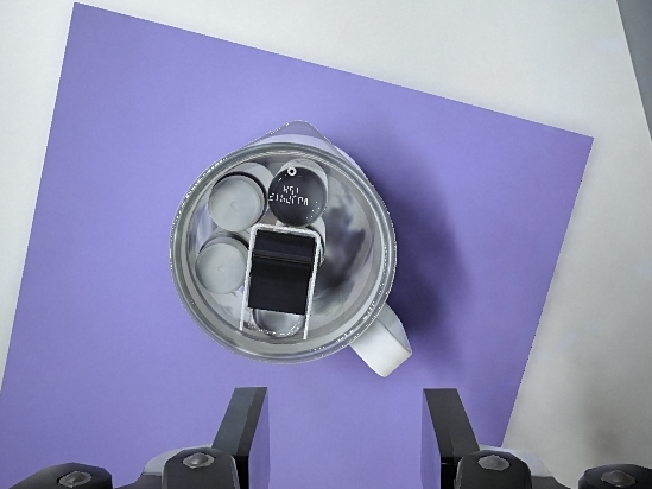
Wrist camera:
Operator: Distance of the spot at pixel 364,401 from the lens in m? Digits only.
Robot: 0.420
Operator: Checking: how far is the spot at pixel 146,33 from my camera right now in m? Digits only.
Robot: 0.388
Operator: For this image, determine the depth of the spot at pixel 540,309. (Unit: m) Digits only.
Robot: 0.411
Operator: Tell me how far into the scene the spot at pixel 483,294 sits, measured from the camera. (Unit: m) Digits only.
Robot: 0.410
Operator: distance camera the spot at pixel 203,76
(Unit: m) Digits only.
Robot: 0.392
